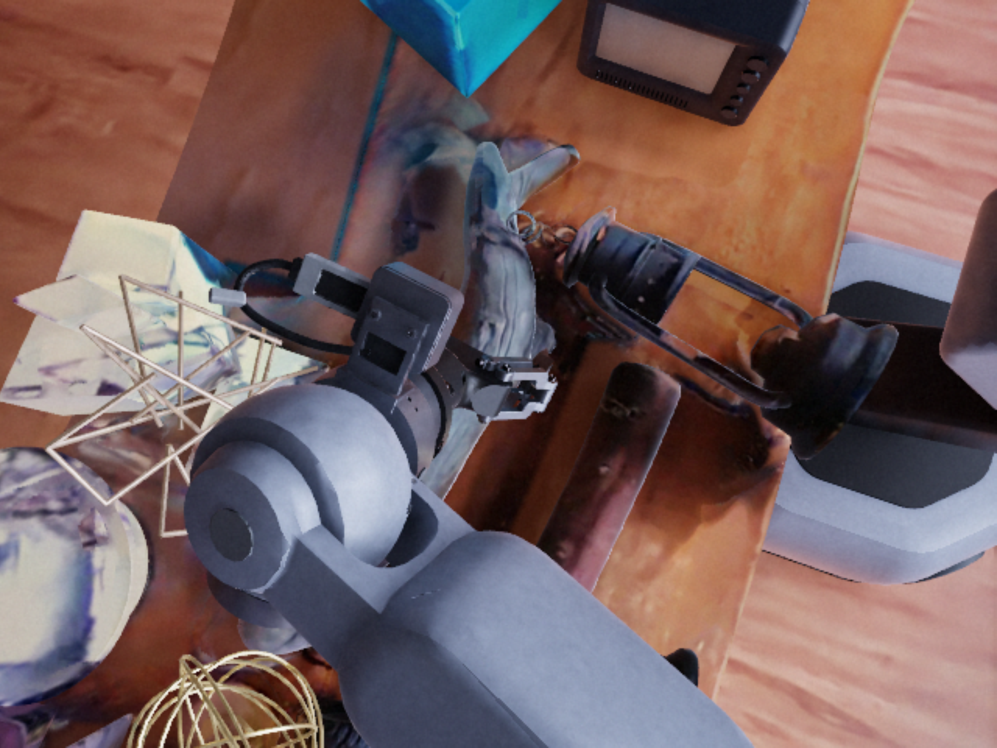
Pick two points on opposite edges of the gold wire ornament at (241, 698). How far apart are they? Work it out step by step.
True span ≈ 13.1 cm
Endpoints: (151, 698), (316, 698)
Span in the image = 316 - 151 = 165 px
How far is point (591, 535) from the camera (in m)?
0.784
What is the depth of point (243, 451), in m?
0.343
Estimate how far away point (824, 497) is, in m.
1.247
